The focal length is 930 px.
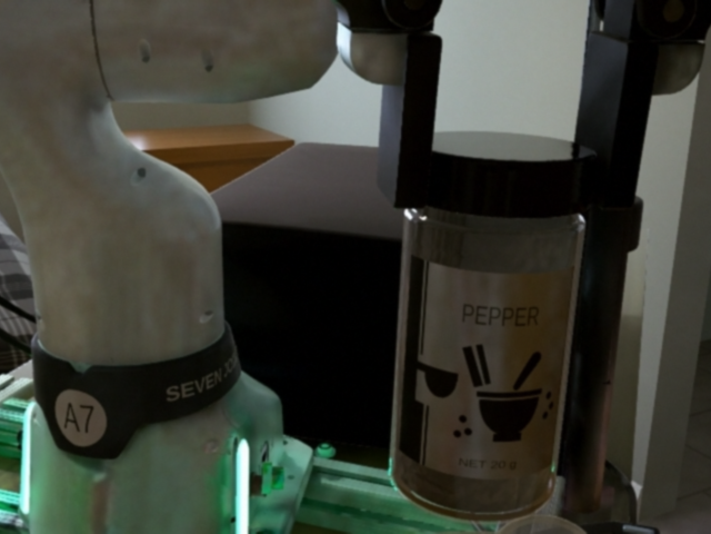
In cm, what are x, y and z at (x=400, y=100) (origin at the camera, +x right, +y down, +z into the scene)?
(1.0, -3.5, 19.7)

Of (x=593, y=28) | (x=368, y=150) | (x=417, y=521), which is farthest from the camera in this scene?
(x=368, y=150)

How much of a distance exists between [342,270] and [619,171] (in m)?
0.571

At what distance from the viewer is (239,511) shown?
21.60 inches

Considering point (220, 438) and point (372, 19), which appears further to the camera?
point (220, 438)

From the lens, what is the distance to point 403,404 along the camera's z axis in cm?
22.8

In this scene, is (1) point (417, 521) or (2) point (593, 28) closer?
(2) point (593, 28)

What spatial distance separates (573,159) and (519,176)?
0.046ft

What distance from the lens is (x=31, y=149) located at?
0.472 m

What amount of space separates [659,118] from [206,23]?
1656 mm

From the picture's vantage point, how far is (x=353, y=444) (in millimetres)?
818

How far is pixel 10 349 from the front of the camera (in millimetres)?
1336

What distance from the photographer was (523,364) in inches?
8.37

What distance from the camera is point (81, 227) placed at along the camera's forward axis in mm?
485

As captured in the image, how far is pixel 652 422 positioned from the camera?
6.792ft

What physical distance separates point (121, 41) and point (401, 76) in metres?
0.303

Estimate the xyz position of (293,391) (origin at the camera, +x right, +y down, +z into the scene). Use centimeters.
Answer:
(-5.4, 10.9, 81.6)

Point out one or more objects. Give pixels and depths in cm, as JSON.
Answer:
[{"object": "pepper container", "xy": [451, 364], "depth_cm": 21.4}]
